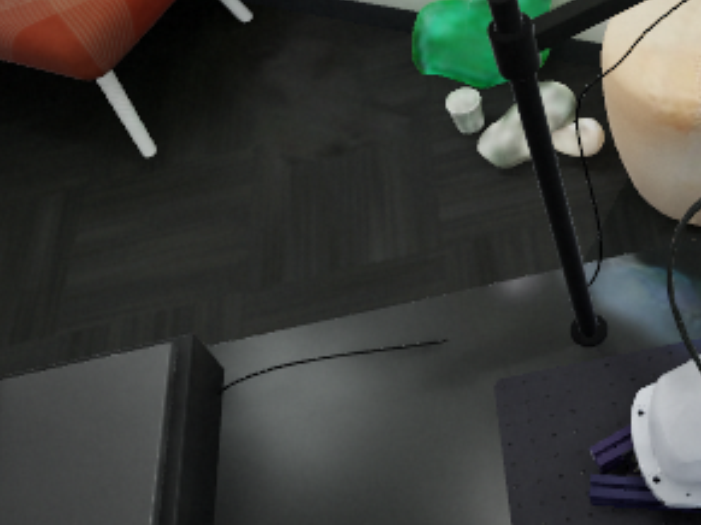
Depth reading at pixel (218, 384)? Roughly is fine. Reply in plain English.

That's 1.3m.

Find the real distance, not the image one, between pixel (311, 461) and pixel (401, 345). Roughly is fine. Reply in plain English.

Looks like 0.2m.

How far is pixel (165, 506) from me, looking through this camera? Roughly is fine. Reply in plain English.

Depth: 1.2m.

depth from camera for pixel (401, 345)
Roughly is fine. Reply in plain English.

Roughly 1.3m from the viewpoint.

depth from camera for pixel (311, 461)
Roughly is fine. Reply in plain English.

It's roughly 1.3m from the lens.

